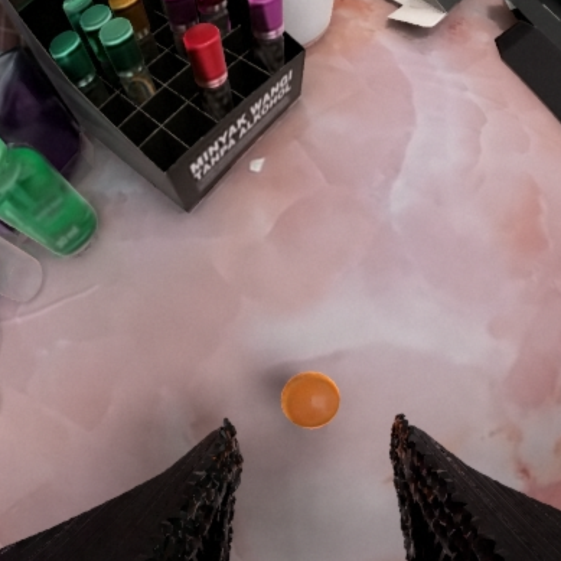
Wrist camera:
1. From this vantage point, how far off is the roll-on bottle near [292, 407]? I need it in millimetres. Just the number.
111
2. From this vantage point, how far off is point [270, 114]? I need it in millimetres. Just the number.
220
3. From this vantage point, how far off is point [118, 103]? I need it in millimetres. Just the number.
206
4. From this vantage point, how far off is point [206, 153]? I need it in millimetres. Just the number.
192
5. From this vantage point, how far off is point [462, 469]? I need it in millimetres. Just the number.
71
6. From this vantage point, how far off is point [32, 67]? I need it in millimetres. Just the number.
163
